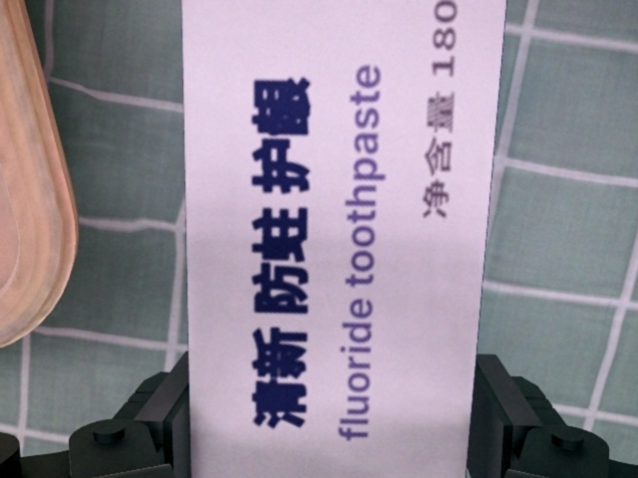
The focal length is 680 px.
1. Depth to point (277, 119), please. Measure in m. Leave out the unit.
0.113
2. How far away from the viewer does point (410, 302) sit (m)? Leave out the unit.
0.118
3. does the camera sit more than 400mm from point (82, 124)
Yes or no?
no
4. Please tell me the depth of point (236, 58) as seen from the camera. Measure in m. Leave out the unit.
0.111
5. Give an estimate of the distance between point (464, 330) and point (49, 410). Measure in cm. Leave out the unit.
16.8
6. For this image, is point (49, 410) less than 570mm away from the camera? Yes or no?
yes
